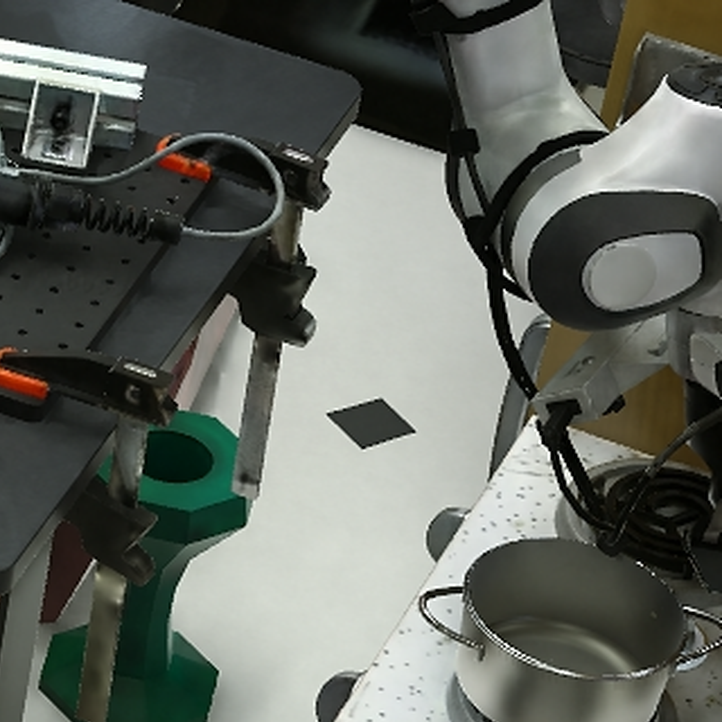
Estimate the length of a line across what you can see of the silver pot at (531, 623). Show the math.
Real size ≈ 13.5 cm
Edges: (485, 553), (652, 715)
Apparent size = √((652 − 485)² + (715 − 553)²) = 233 px
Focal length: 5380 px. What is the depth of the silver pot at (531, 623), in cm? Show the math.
Depth = focal length × real size ÷ apparent size = 5380 × 13.5 ÷ 233 = 311.7 cm
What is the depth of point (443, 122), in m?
4.67
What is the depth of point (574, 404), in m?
3.06
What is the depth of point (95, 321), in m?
3.10
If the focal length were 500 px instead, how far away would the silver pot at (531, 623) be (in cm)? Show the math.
Depth = focal length × real size ÷ apparent size = 500 × 13.5 ÷ 233 = 29.0 cm
